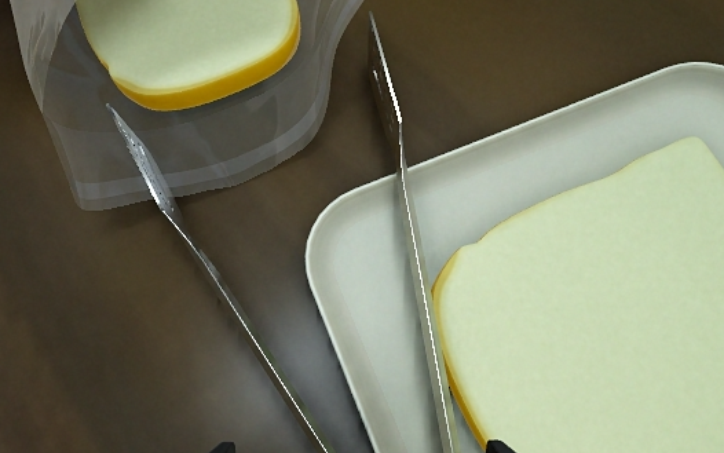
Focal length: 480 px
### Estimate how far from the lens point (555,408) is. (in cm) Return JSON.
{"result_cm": 17.4}

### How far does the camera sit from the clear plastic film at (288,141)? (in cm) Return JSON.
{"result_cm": 22.4}

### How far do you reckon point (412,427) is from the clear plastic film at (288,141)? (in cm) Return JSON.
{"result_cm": 13.5}

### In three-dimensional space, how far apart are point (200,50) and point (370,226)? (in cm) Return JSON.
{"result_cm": 12.1}

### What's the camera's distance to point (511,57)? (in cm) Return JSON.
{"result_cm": 24.9}

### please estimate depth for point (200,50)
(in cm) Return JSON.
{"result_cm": 23.0}

